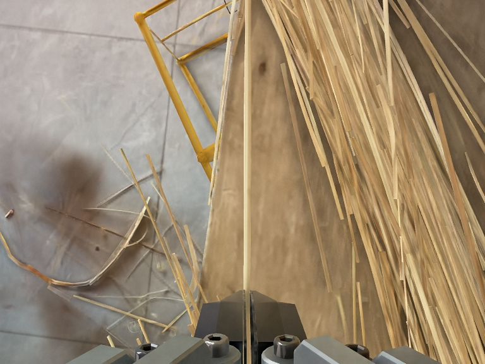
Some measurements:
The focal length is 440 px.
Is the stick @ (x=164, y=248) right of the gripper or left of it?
left
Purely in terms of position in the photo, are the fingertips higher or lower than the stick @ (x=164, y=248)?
lower
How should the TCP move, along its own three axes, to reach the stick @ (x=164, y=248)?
5.5 cm to the left, 1.1 cm down, 14.0 cm forward
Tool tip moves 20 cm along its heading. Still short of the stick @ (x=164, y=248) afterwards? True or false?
false
